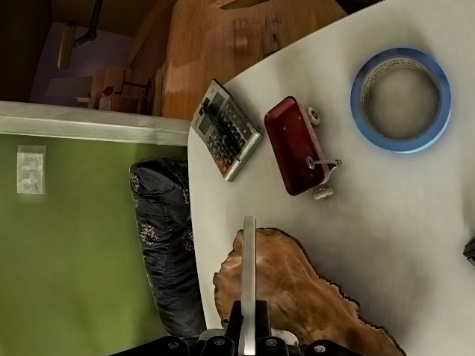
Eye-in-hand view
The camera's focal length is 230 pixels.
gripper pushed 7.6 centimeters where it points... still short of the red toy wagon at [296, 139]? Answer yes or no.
Yes
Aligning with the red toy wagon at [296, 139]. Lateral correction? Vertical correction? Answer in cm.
4.4 right; 12.1 up
